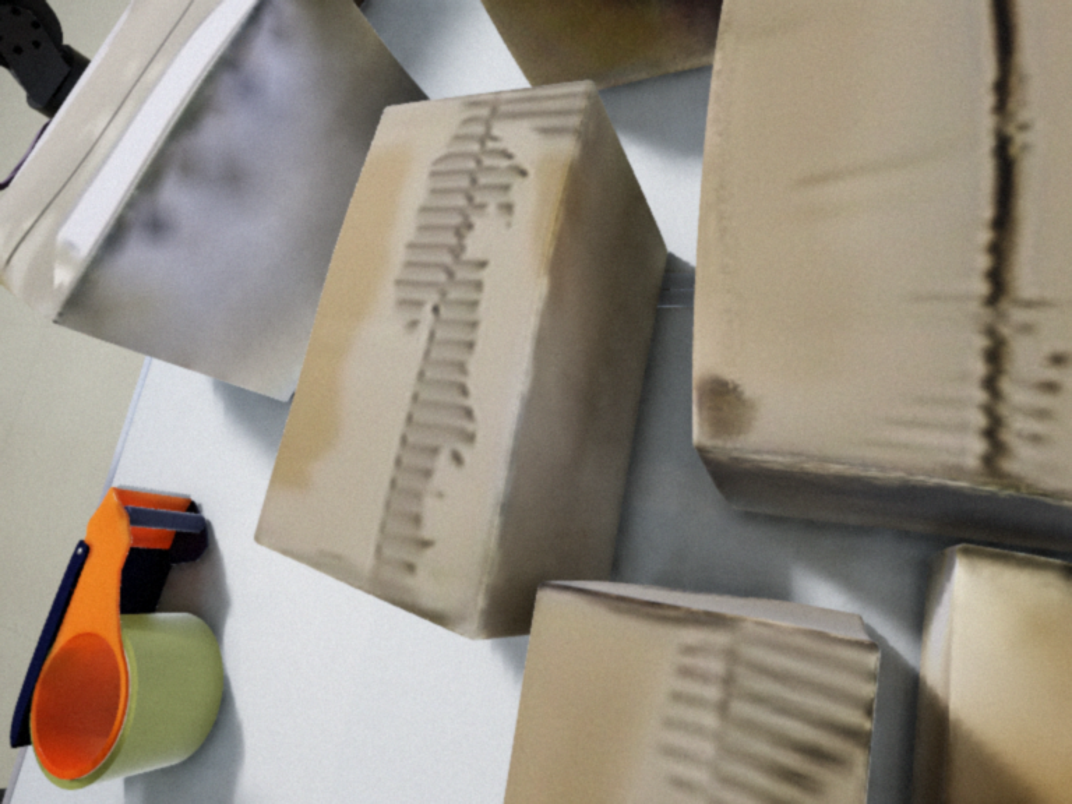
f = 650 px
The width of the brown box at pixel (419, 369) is 6.0 inches.
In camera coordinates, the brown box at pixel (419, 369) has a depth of 9.0 inches.
